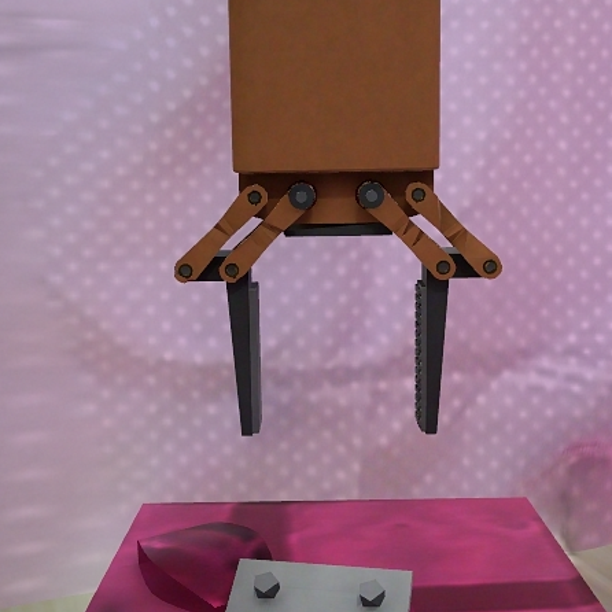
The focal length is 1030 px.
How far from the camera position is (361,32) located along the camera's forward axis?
1.319 feet

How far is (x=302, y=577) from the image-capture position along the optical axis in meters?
0.16

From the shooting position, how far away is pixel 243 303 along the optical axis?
0.43m

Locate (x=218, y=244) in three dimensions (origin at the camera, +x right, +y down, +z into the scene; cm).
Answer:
(-3.6, -2.5, 42.2)

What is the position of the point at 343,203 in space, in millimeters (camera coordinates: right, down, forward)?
(15, -42, 423)

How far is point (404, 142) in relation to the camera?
0.41 meters

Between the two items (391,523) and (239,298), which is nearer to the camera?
(391,523)

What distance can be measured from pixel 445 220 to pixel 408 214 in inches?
0.60

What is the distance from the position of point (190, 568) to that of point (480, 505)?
0.453 feet

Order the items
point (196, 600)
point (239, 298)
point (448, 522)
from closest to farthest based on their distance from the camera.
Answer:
point (196, 600) < point (448, 522) < point (239, 298)

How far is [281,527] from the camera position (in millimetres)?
399

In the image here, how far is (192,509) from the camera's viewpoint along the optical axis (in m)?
0.42

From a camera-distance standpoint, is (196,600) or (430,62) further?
(430,62)

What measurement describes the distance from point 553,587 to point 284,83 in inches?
8.34

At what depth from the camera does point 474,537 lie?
38.4 cm

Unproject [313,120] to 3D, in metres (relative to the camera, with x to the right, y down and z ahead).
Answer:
(0.003, -0.074, 0.408)

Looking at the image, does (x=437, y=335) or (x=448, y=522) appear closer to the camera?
(x=448, y=522)

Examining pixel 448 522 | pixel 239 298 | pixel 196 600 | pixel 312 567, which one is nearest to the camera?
pixel 312 567

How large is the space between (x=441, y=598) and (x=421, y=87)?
195mm

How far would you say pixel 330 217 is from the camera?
424 mm

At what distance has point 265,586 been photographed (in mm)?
155

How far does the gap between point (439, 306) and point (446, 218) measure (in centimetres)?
3.7

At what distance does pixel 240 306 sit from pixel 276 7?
0.12m
